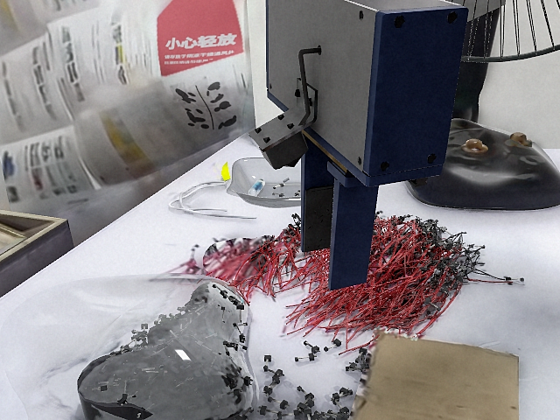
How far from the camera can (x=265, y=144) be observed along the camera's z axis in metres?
0.325

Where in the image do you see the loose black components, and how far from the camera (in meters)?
(307, 413), 0.416 meters

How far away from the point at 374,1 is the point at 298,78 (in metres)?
0.081

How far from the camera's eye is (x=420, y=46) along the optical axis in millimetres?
254

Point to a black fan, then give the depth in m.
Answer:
(488,171), 0.724 m

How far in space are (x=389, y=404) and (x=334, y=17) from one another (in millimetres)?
283

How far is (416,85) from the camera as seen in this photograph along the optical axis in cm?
26.2

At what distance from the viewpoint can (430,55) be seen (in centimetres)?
25.8

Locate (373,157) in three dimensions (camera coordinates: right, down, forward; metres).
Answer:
(0.045, -0.025, 0.273)

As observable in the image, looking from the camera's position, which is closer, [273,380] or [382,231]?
[273,380]

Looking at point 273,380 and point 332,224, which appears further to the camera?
point 273,380

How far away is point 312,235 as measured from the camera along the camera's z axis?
40.7cm

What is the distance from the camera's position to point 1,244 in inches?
37.04

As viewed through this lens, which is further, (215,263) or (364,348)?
(215,263)

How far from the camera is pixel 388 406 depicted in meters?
0.420

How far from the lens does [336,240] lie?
35.3 cm

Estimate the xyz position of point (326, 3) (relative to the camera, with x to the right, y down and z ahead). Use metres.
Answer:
(0.024, -0.105, 0.289)

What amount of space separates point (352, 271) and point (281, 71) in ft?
0.454

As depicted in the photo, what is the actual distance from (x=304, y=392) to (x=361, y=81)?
267 millimetres
